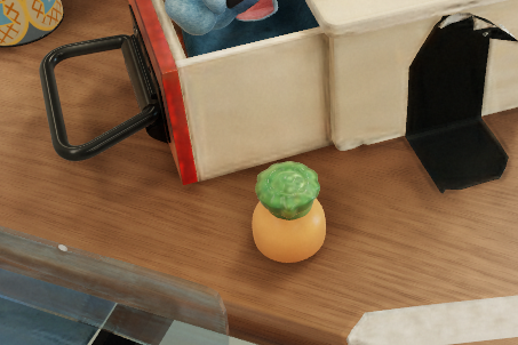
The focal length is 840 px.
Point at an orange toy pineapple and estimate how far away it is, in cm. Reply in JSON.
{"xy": [291, 234], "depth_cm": 42.2}
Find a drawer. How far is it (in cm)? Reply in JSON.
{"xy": [230, 113], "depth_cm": 45.2}
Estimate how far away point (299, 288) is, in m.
0.42
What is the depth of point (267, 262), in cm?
43.5
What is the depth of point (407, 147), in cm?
49.4
